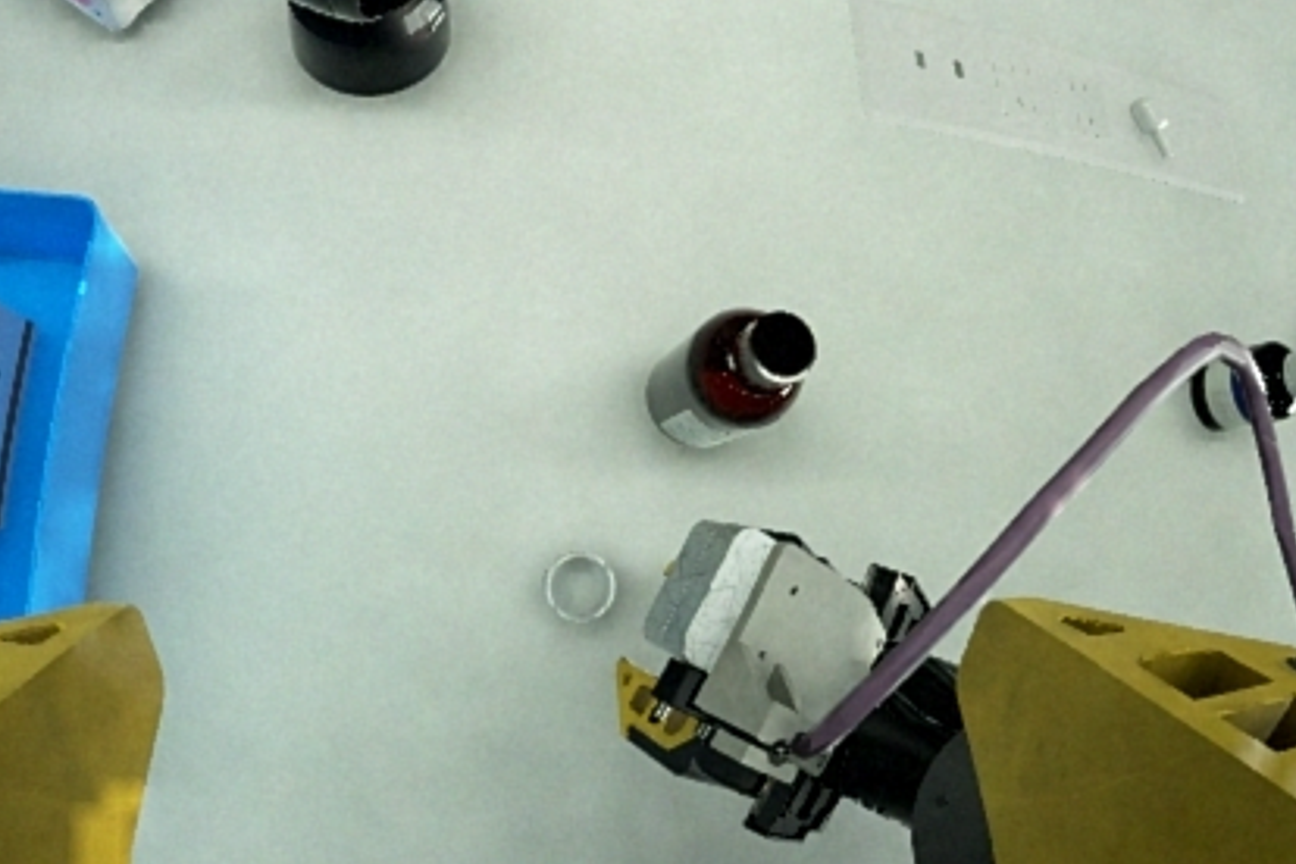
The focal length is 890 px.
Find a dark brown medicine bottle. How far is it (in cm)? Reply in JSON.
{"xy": [690, 396], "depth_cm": 33.9}
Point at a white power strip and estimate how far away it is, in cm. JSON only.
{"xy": [1003, 104], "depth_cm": 45.9}
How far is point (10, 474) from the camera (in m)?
0.368
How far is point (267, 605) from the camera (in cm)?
37.8
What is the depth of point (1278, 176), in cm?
48.9
